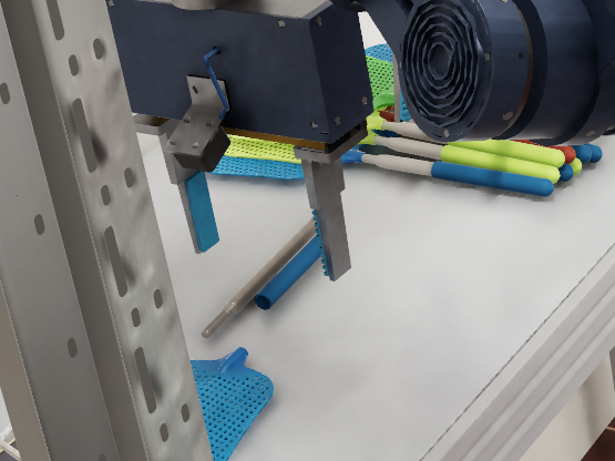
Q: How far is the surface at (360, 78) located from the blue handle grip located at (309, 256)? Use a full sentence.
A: As the crow flies, the surface at (360, 78) to the blue handle grip located at (309, 256) is 0.233 metres.
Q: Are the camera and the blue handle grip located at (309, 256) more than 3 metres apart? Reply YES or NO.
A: NO.
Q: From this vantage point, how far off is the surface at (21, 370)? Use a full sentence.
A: The camera depth at the surface at (21, 370) is 0.866 metres.
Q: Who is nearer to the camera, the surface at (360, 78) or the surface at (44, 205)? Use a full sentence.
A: Out of the surface at (360, 78) and the surface at (44, 205), closest to the camera is the surface at (44, 205).
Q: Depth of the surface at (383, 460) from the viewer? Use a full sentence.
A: The photo places the surface at (383, 460) at a depth of 1.149 metres.
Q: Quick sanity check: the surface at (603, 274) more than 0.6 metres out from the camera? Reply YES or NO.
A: YES.
